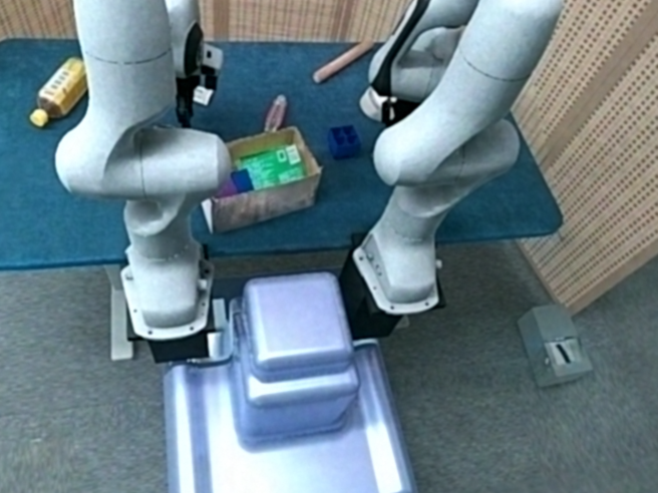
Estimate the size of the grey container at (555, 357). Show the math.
Real span ≈ 28.2 cm
Edges: (542, 306), (567, 381)
Span in pixels = √((567 - 542)² + (381 - 306)²) = 79 px
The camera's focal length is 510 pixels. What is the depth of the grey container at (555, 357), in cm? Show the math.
Distance = focal length · real span / span in pixels = 510 · 28.2 / 79 = 182.1 cm
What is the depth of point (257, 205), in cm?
112.4
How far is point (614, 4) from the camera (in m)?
1.462
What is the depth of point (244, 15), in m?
2.053
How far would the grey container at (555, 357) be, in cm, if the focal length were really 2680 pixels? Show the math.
Distance = focal length · real span / span in pixels = 2680 · 28.2 / 79 = 956.7 cm
